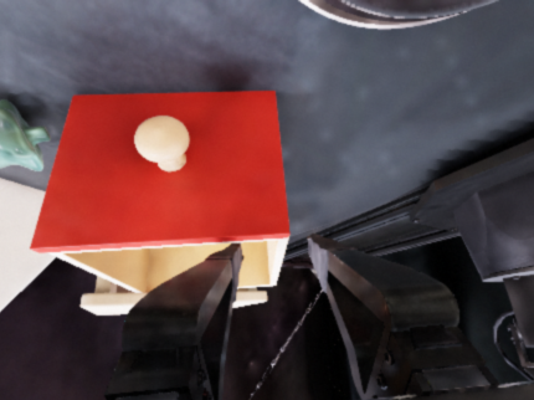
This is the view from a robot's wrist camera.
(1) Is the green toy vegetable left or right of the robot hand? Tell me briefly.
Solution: From what I can see, left.
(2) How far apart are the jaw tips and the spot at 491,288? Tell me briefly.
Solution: Looks like 42.7 cm.
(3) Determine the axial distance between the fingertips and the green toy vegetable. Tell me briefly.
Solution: Around 3.6 cm forward.
